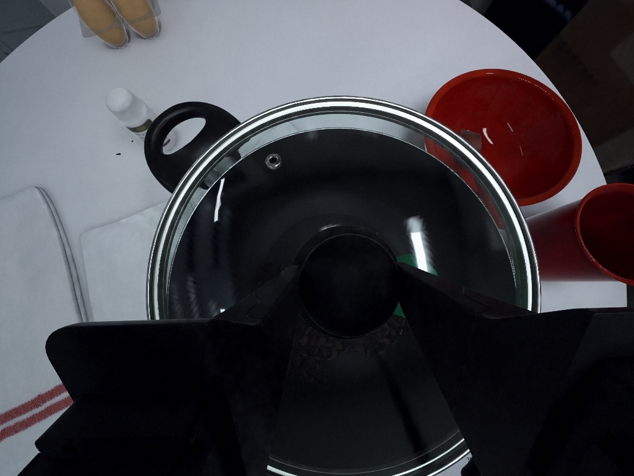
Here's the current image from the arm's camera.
- For this image, determine the depth of the white salt shaker at pixel (119, 96). In millimeters, please. Just the number.
= 240
- What is the depth value of pixel (131, 302) (millimeters)? Just the number.
= 257
- If you stretched a string from pixel (554, 223) straight to the white salt shaker at pixel (119, 96), how long would it be (millimeters)? Just the number.
= 456
- Does the gap between the lens and pixel (196, 370) exceed 20 millimetres? (Y/N)
= Y.
- Depth reading at pixel (554, 223) (millimeters)? Just the number.
= 217
- In this picture, how far from the camera is pixel (217, 141) (millimeters)? Just the number.
= 151
